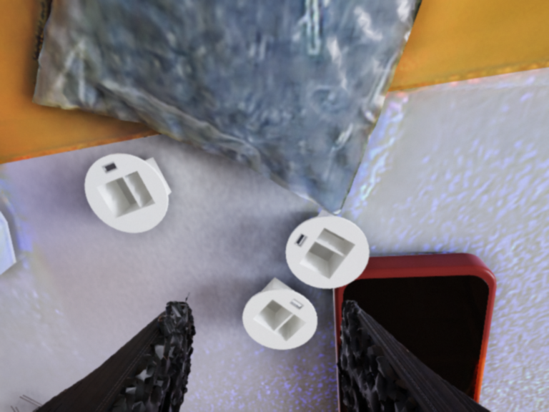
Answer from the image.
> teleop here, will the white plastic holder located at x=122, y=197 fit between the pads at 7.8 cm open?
yes
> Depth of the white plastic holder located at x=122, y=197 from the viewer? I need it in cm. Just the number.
15.2
